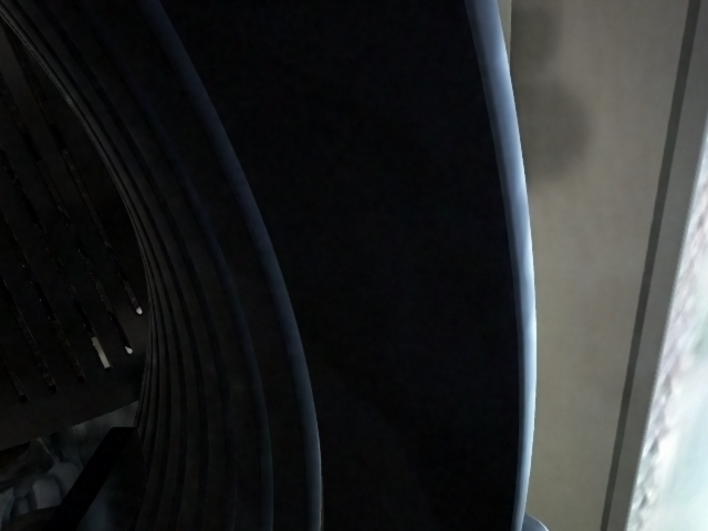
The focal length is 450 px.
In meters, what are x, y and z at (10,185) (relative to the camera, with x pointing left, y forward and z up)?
(0.311, 0.400, 0.073)

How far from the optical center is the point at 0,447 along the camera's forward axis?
0.42 meters

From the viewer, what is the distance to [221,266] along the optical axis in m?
0.13

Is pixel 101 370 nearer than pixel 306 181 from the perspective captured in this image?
No

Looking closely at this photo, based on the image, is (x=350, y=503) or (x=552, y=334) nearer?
(x=350, y=503)

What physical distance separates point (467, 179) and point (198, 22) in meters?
0.05

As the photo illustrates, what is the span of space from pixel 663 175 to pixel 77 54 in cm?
36.5

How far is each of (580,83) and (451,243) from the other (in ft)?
1.22

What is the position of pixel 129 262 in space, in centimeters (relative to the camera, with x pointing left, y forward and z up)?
(22.7, 45.1, 0.3)

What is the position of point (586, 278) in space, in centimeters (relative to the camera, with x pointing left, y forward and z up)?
(-20.9, 41.6, -1.2)

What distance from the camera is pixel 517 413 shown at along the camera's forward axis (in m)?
0.08

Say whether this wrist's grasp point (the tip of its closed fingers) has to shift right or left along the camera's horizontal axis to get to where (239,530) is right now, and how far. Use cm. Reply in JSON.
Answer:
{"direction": "left", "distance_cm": 2.7}

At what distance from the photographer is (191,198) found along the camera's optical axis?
0.407ft

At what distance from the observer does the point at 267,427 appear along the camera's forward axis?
161 millimetres

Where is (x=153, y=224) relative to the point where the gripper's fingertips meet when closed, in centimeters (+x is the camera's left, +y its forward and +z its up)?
(5.7, 2.4, 6.6)

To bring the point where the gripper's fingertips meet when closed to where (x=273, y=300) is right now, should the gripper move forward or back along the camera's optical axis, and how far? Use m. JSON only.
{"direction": "back", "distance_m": 0.030}

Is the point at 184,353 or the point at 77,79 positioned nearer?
the point at 77,79

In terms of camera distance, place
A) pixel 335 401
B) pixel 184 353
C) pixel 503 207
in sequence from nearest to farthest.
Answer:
pixel 503 207 < pixel 335 401 < pixel 184 353

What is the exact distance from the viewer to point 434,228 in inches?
2.74

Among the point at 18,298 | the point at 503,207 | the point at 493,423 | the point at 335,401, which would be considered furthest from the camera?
the point at 18,298

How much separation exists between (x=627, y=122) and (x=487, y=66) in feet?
1.17

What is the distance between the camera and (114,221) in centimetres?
43.5

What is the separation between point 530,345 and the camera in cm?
7.5

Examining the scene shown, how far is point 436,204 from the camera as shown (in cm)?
6.7

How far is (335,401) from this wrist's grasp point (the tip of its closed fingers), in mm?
38

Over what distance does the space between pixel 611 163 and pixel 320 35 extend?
0.37 m

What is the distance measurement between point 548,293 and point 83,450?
53.5 cm
